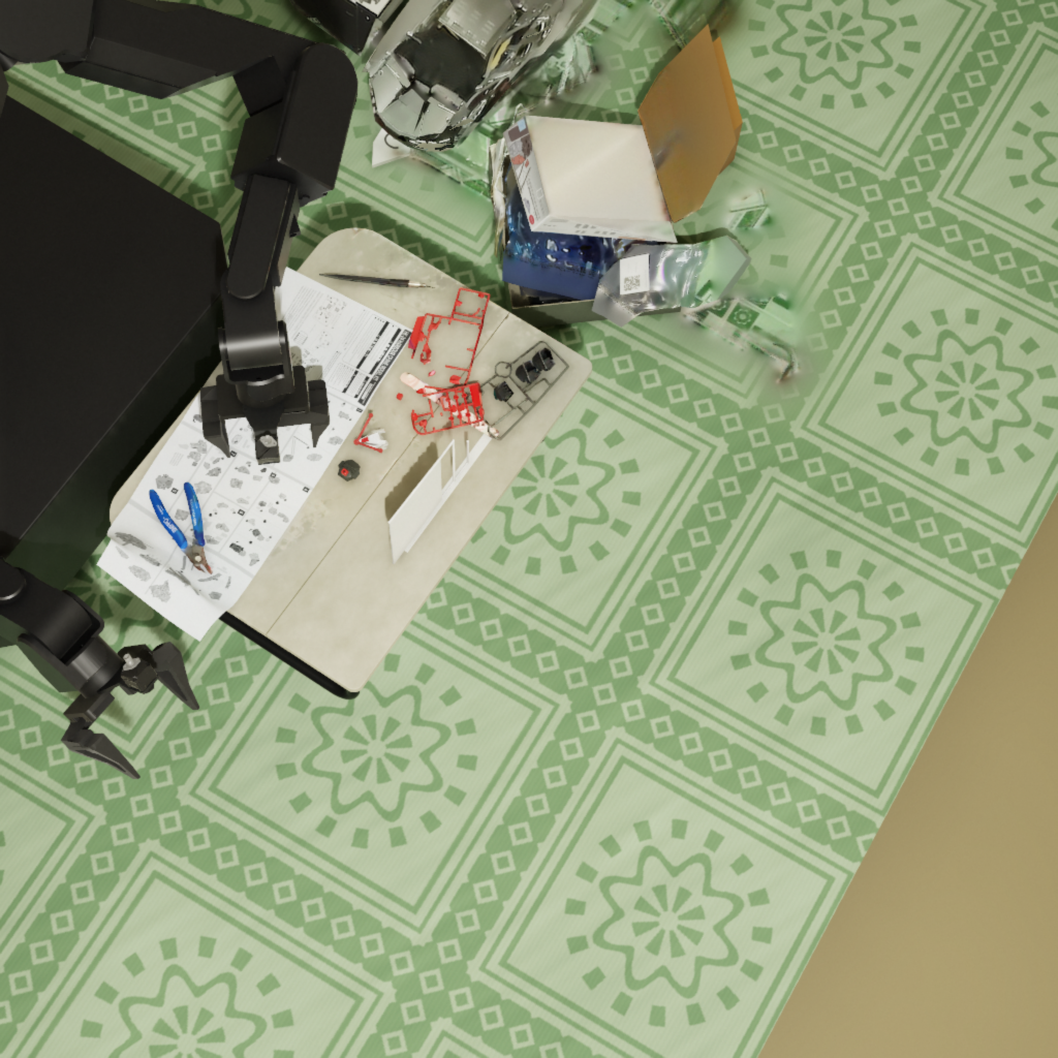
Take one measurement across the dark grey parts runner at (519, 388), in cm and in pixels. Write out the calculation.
Real span ~ 7.2 cm
Opposite edges: (495, 365), (535, 404)
Apparent span = sqrt((535 - 495)**2 + (404 - 365)**2) = 56 px
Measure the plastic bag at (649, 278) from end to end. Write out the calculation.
Real span ~ 21.1 cm
Opposite edges: (596, 293), (746, 253)
Apparent span = sqrt((746 - 596)**2 + (293 - 253)**2) = 155 px
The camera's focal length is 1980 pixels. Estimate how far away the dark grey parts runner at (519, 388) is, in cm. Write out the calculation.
Distance = focal length * real span / apparent span = 1980 * 7.2 / 56 = 254.6 cm
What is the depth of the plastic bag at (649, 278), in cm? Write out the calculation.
Distance = focal length * real span / apparent span = 1980 * 21.1 / 155 = 269.5 cm
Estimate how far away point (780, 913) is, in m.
2.417
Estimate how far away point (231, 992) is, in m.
2.363
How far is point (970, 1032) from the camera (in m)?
2.373
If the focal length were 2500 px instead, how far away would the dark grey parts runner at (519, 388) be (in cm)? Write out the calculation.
Distance = focal length * real span / apparent span = 2500 * 7.2 / 56 = 321.4 cm
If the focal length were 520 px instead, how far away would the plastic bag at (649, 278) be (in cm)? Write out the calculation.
Distance = focal length * real span / apparent span = 520 * 21.1 / 155 = 70.8 cm
